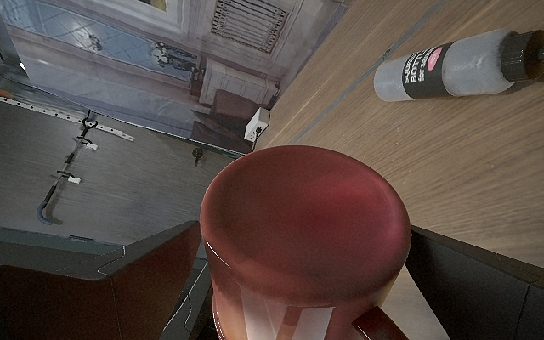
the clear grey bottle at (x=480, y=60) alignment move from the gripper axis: Right: 7.4 inches / up: 3.9 inches
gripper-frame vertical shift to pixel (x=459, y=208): Down: 2.1 inches
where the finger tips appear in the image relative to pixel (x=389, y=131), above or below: Below
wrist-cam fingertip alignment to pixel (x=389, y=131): Right: 6.8 inches / up: 0.7 inches
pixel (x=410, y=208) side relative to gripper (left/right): Right
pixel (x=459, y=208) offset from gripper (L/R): Right: 7.6 inches
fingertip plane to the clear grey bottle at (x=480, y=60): 6.5 inches
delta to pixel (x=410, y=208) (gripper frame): Right: 6.6 inches / down: 2.9 inches / forward: 8.3 inches
